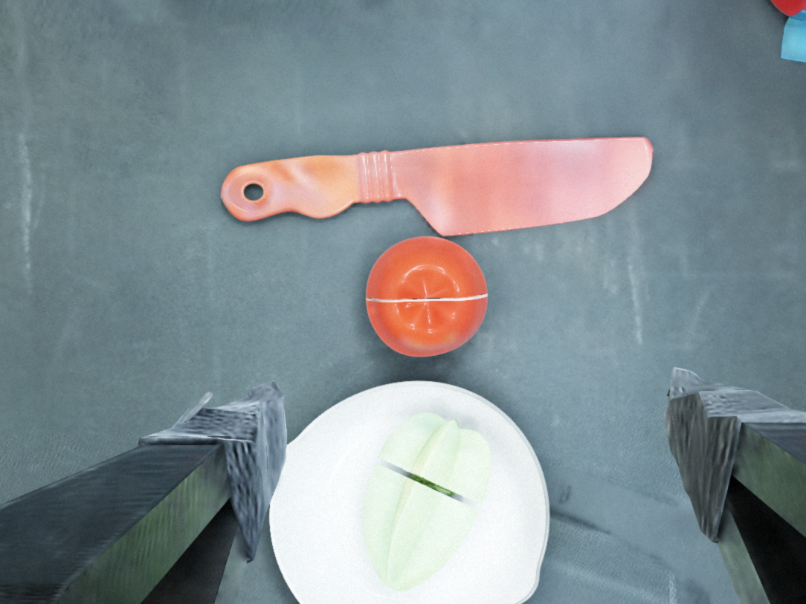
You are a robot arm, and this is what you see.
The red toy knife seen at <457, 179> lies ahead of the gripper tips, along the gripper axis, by 24 cm.
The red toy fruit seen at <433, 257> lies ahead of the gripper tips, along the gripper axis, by 18 cm.
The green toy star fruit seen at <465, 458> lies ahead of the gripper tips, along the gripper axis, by 15 cm.
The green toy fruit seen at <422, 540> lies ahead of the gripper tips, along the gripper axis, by 13 cm.
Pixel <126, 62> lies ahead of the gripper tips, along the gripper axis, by 27 cm.
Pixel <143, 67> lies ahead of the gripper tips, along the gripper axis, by 27 cm.
